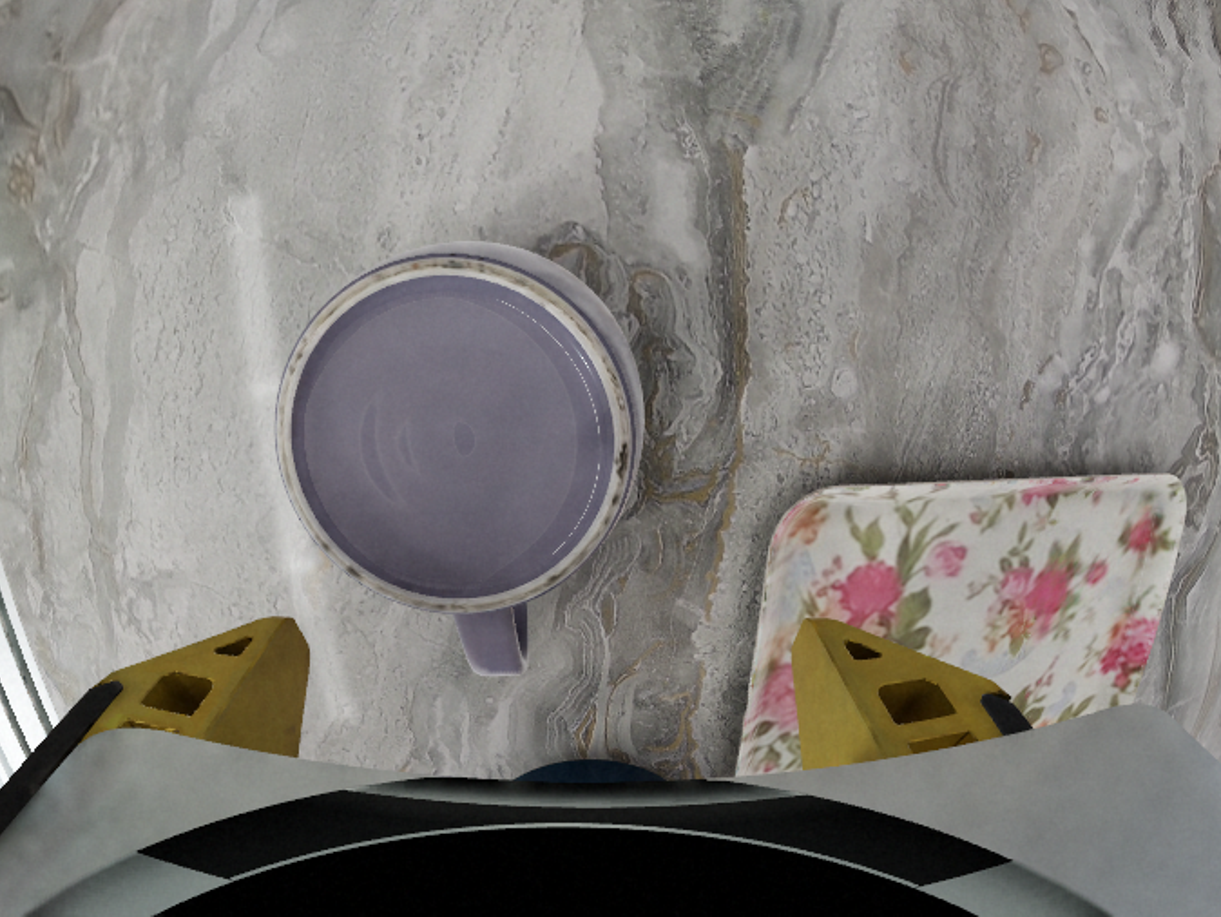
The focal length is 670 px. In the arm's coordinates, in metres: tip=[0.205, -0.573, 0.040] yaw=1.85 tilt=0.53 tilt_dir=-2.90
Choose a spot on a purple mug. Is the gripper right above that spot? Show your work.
Purple mug: at (519, 385)
Going straight down, the gripper lands at: (548, 590)
Error right in the picture ≈ -0.006 m
Error up in the picture ≈ 0.044 m
Picture right, in the arm's axes = (cos(yaw), sin(yaw)) = (cos(1.85), sin(1.85)) = (-0.276, 0.961)
Picture up, in the arm's axes = (-sin(yaw), cos(yaw)) = (-0.961, -0.276)
Move = error right × picture right + error up × picture up = -0.006 × (-0.276, 0.961) + 0.044 × (-0.961, -0.276) = (-0.041, -0.018) m
New position = tip + move = (0.205, -0.573) + (-0.041, -0.018) = (0.164, -0.591) m
Length of the move = √((-0.041)² + (-0.018)²) = 0.045 m
Lined up (within 0.02 m)? 0.045 ≥ 0.02, so no
